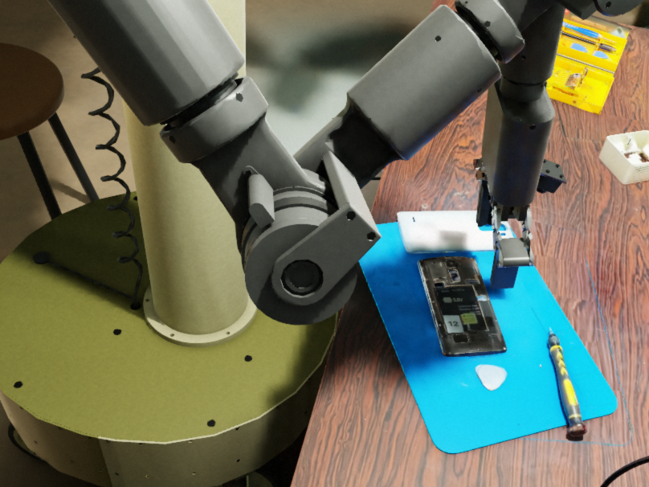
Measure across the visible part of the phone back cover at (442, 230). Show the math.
True span ≈ 9.9 cm
Edge pixels: (400, 232), (480, 230)
Apparent span = √((480 − 400)² + (232 − 230)²) = 80 px
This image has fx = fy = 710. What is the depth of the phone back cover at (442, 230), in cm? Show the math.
Depth = focal length × true span ÷ apparent span = 710 × 9.9 ÷ 80 = 87.9 cm
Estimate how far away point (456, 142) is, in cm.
100.1
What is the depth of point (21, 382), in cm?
108.1
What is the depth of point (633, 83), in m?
1.202
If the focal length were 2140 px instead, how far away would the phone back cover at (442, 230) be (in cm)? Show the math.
Depth = focal length × true span ÷ apparent span = 2140 × 9.9 ÷ 80 = 264.8 cm
